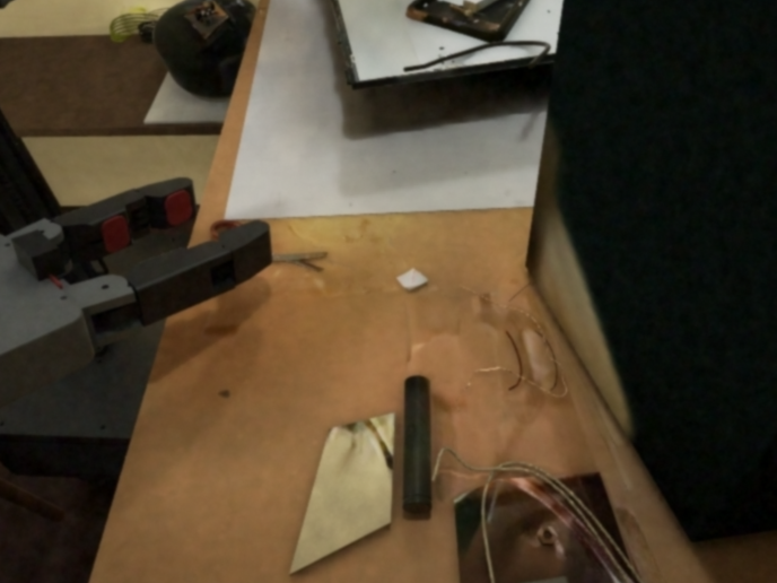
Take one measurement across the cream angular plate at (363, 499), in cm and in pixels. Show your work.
True size: about 6.5 cm
Edge pixels: (314, 486), (391, 507)
Size in the image = sqrt((391 - 314)^2 + (507 - 486)^2) = 80 px
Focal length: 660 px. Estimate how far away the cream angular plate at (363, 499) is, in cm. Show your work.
Distance from the camera = focal length * true size / size in the image = 660 * 6.5 / 80 = 53.6 cm
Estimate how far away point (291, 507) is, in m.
0.527
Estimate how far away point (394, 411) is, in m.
0.576
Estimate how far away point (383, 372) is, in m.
0.603
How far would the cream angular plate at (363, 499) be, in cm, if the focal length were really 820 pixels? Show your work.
Distance from the camera = focal length * true size / size in the image = 820 * 6.5 / 80 = 66.6 cm
